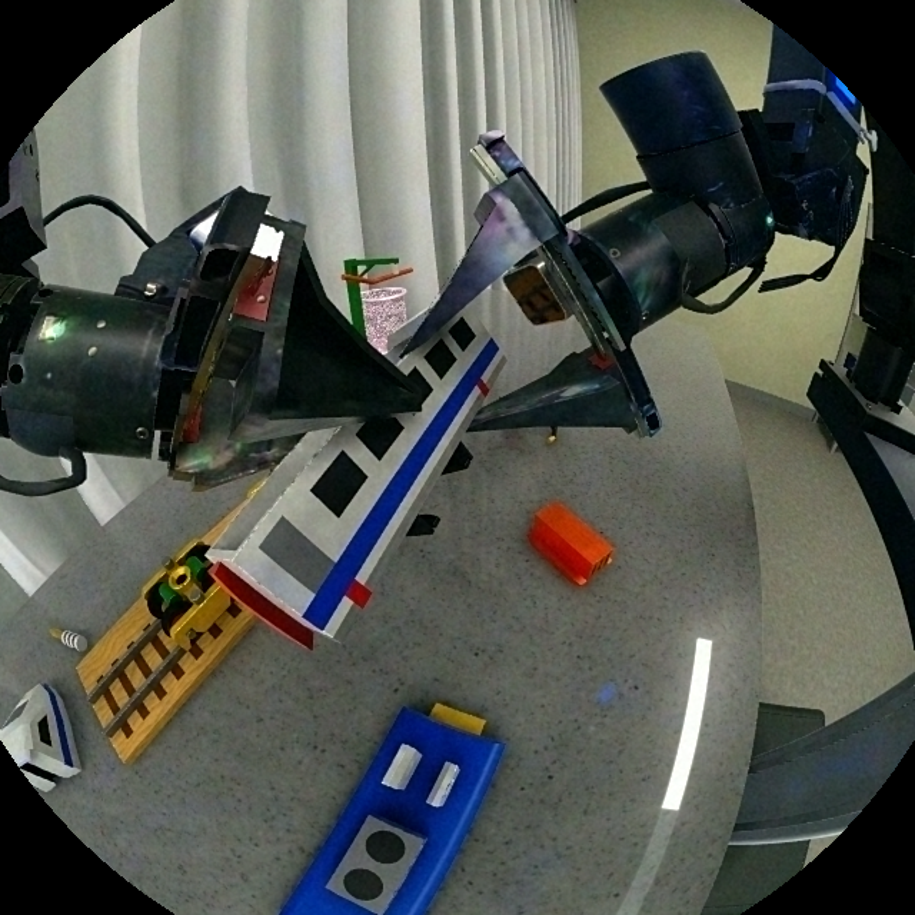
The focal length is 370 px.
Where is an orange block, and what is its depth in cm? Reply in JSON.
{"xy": [569, 551], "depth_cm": 24.6}
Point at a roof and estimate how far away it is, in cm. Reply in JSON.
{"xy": [416, 791], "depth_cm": 12.9}
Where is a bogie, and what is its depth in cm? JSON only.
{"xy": [170, 581], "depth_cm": 19.2}
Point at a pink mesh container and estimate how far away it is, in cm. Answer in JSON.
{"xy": [383, 352], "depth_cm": 59.6}
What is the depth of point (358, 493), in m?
0.126
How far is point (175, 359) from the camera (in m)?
0.087
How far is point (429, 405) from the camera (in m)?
0.162
